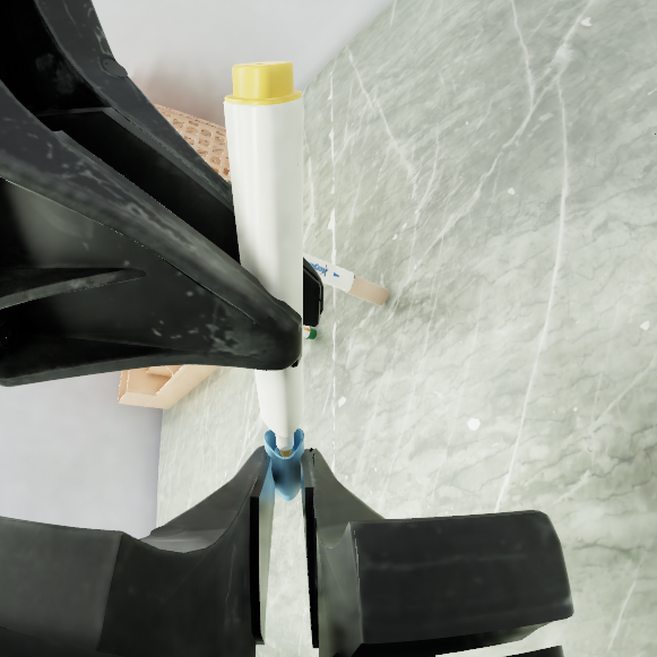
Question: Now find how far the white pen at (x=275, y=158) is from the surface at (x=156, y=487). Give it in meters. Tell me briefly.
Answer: They're about 0.749 metres apart.

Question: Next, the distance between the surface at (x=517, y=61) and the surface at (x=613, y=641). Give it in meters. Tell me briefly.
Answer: They're about 0.328 metres apart.

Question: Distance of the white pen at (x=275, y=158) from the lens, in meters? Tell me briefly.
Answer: I'd say 0.065 metres.

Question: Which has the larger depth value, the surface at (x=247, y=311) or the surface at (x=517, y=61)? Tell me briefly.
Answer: I'd go with the surface at (x=517, y=61).

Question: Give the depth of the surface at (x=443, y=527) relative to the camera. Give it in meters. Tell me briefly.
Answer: Somewhere near 0.033 metres.

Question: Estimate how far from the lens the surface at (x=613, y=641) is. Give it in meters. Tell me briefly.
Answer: It's about 0.105 metres away.

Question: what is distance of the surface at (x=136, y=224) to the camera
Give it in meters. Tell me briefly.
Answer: That's 0.068 metres.

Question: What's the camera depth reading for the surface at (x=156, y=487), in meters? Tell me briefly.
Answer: That's 0.676 metres.

